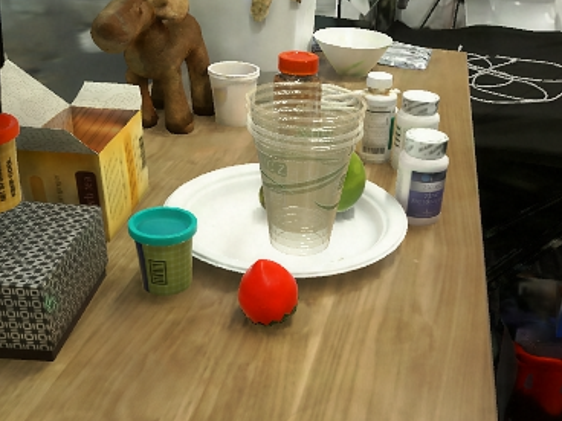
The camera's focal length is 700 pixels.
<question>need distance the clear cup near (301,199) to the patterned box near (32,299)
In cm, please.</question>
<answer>Best guess: 21.5 cm.</answer>
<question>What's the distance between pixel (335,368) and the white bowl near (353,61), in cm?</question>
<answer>Approximately 67.9 cm.</answer>
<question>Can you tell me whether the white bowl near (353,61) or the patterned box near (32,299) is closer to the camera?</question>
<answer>The nearer one is the patterned box.</answer>
